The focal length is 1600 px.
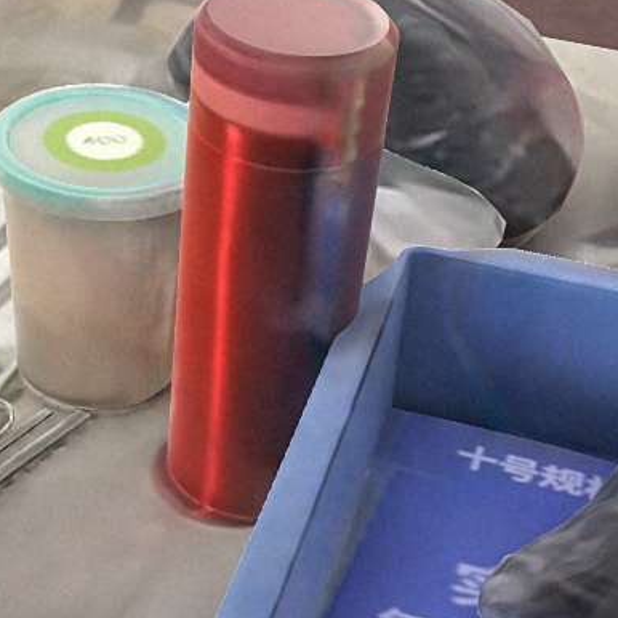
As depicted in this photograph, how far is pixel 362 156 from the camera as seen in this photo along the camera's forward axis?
50.1 centimetres

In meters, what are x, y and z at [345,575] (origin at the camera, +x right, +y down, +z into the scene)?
(0.012, 0.090, 0.540)

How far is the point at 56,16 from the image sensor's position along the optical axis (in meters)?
0.880

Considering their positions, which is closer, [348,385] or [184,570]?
[348,385]

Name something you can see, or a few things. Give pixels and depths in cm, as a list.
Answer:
- red thermos flask (256, 295): 52.0 cm

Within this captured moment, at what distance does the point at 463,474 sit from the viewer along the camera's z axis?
0.591 meters

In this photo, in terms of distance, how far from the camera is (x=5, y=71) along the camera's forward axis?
82.6cm

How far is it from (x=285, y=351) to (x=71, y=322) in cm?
9.8

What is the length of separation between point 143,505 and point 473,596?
4.91 inches

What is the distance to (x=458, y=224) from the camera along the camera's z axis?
0.664m

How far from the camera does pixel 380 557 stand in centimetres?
54.9

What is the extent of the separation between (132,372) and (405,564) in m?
0.133

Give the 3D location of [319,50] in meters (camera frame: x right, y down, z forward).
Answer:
(0.003, -0.077, 0.477)

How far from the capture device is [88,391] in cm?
60.9

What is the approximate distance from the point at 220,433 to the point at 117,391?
0.229ft

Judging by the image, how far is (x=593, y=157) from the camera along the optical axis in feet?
2.669

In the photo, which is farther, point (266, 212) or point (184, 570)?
point (184, 570)

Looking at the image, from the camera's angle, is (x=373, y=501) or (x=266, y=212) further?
(x=373, y=501)
